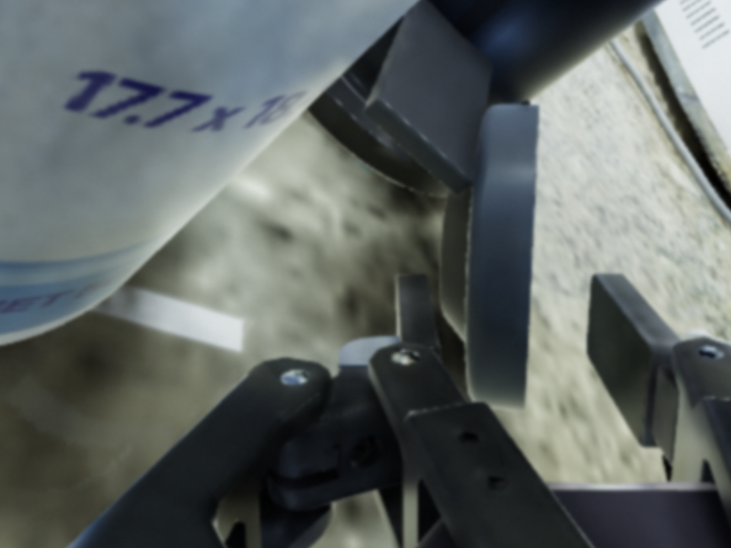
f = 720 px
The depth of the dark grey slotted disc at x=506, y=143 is 18 cm.
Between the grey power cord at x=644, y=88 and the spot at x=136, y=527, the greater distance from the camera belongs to the grey power cord at x=644, y=88.
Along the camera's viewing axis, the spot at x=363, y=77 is 24 cm out.
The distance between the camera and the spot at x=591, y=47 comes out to 24 cm.
